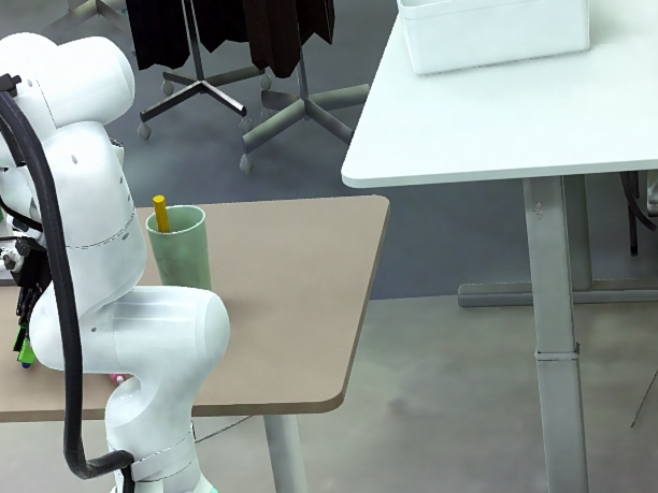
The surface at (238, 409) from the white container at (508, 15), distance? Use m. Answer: 1.16 m.
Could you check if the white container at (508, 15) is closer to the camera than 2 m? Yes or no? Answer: No.
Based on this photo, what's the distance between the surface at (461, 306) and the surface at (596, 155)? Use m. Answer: 1.40 m.
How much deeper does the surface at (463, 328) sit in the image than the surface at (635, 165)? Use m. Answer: 1.32 m.
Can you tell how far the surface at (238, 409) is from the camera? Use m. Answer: 2.63 m.
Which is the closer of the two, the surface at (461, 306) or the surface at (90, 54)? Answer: The surface at (90, 54).
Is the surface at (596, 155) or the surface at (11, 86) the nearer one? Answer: The surface at (11, 86).
